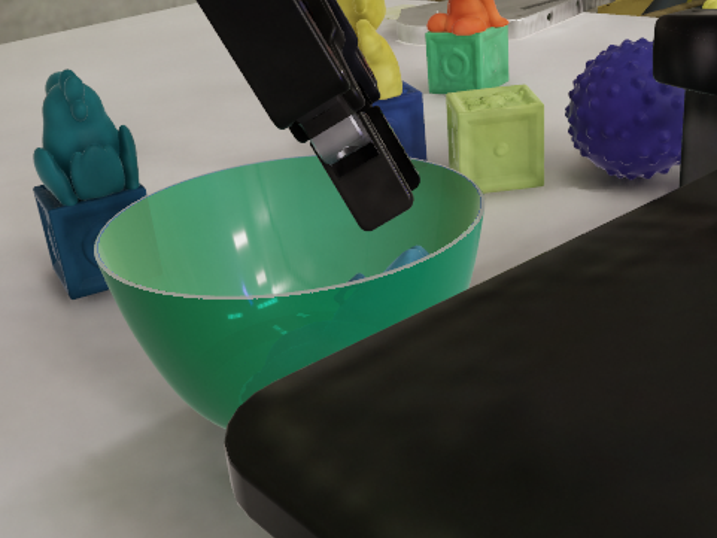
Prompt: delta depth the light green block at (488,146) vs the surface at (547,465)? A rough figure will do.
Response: About 42 cm.

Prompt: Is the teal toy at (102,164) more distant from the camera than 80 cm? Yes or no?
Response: No

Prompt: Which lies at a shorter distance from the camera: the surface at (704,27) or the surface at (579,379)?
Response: Closer: the surface at (579,379)

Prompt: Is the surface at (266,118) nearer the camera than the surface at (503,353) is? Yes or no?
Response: No

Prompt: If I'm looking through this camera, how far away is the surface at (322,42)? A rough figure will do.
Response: 30 cm or so.

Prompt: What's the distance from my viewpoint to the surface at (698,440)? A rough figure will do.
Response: 18 cm from the camera.

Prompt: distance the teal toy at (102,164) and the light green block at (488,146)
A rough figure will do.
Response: Approximately 24 cm.

